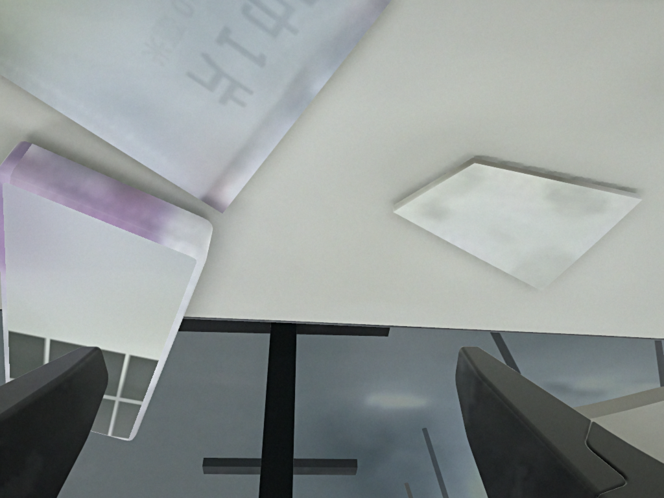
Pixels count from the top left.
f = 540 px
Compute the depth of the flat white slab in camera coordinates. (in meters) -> 0.190
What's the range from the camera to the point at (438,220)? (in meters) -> 0.192
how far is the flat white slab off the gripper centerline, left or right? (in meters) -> 0.084 to the right
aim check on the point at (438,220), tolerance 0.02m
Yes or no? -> No.
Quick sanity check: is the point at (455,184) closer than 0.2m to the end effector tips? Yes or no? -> Yes.
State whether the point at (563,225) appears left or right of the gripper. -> right
